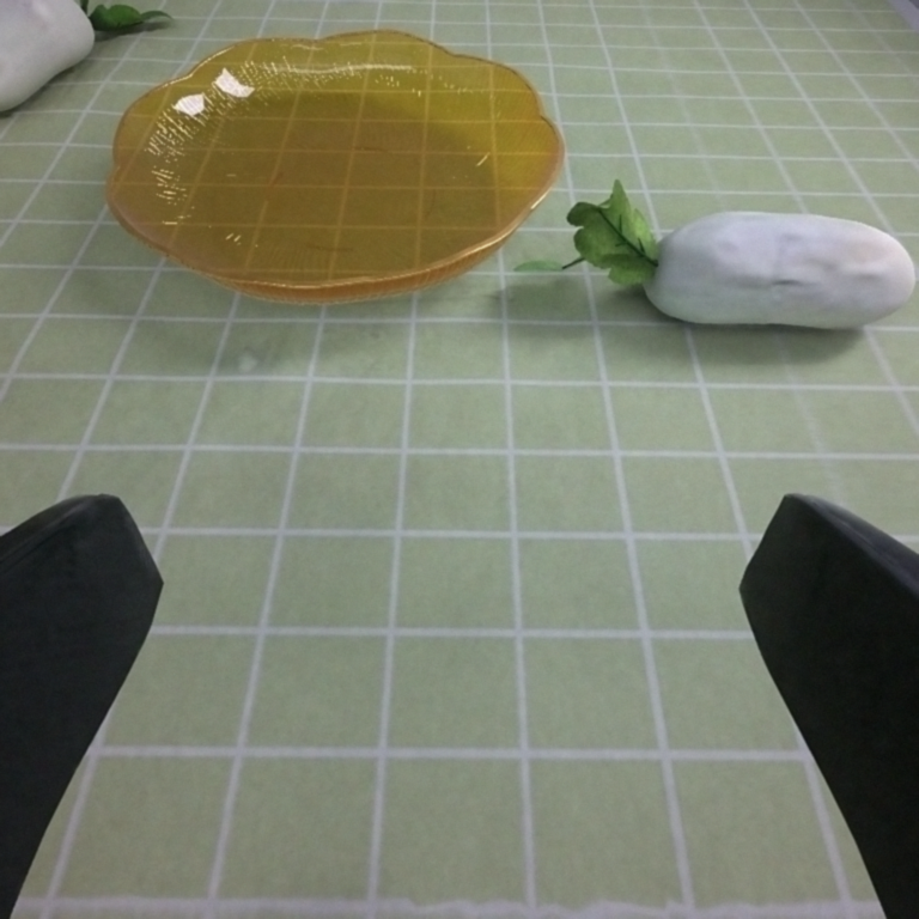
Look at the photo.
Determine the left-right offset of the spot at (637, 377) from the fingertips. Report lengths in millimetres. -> Right 88 millimetres
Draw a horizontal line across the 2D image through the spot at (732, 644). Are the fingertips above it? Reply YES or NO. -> YES
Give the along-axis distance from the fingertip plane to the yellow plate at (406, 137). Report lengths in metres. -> Around 0.36 metres
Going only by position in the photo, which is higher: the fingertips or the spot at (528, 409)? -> The spot at (528, 409)
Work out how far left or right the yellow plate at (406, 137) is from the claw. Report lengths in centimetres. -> Left 3 centimetres
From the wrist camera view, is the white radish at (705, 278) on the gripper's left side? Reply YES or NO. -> NO
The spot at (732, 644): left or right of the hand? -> Right
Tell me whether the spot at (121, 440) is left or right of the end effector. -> Left
